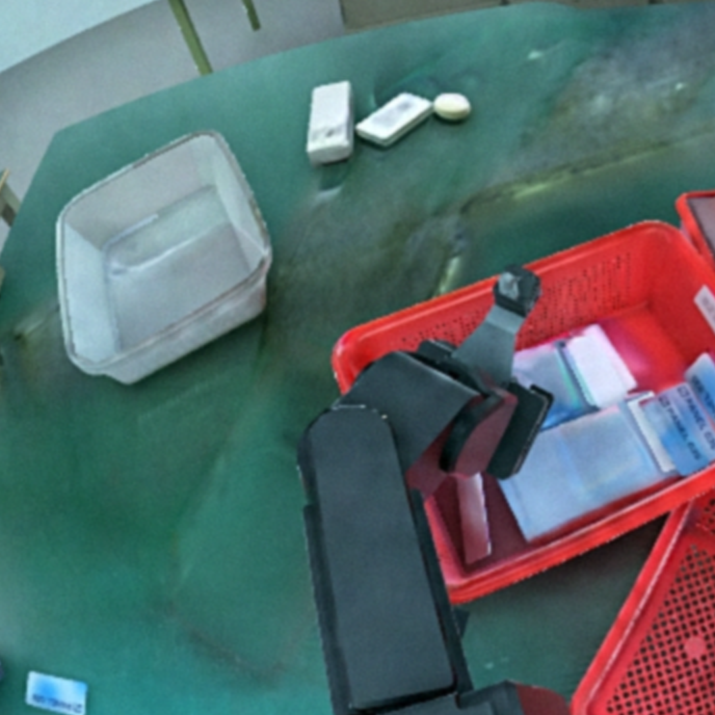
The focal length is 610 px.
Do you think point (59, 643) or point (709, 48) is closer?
point (59, 643)

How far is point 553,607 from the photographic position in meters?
0.447

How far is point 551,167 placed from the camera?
0.724m

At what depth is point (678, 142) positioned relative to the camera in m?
0.702

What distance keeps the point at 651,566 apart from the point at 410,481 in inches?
8.87

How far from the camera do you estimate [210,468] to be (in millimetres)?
602

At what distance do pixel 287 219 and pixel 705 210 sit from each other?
0.513 m

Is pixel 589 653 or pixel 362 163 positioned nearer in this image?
pixel 589 653

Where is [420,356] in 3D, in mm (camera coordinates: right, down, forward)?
(40, -1, 382)

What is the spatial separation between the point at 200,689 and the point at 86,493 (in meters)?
0.260

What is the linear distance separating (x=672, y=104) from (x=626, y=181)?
0.206 metres

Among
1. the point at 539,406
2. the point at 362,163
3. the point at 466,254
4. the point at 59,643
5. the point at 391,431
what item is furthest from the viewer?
the point at 362,163

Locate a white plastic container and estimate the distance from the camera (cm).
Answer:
(119,254), 83.4 cm

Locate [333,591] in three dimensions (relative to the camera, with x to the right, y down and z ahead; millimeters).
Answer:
(-11, 95, 235)

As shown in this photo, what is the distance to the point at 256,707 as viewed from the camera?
1.507ft

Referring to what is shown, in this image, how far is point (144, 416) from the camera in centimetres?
66.1

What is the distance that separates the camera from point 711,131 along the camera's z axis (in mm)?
701

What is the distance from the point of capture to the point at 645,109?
29.69 inches
